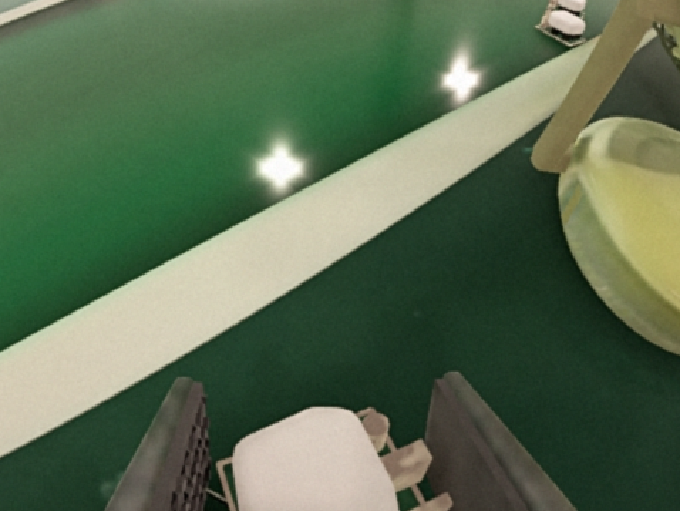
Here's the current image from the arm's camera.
### Which vertical way does the arm shift, in its camera's picture, to aim straight at the pale green desk fan seen at <633, 175>?
up

### How far does the pale green desk fan seen at <633, 175> lie from the point of view of this shot in meters?
~0.167 m

### What side-to-side motion aligns the claw with the pale green desk fan seen at <633, 175> in meters?
right by 0.149 m

